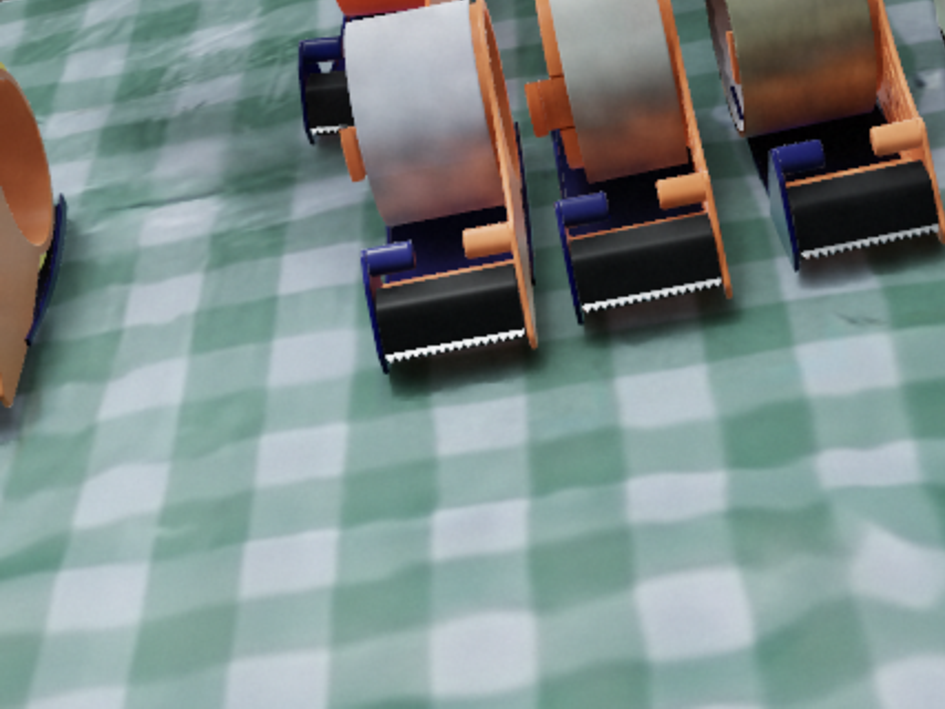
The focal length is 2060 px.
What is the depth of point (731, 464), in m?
0.674
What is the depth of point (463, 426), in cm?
71.7
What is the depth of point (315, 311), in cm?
79.4
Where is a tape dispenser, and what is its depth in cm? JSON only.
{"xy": [457, 278], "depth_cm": 74.0}
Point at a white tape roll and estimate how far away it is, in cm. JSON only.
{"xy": [410, 131], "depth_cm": 77.1}
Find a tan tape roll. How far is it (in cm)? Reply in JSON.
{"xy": [822, 58], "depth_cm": 77.7}
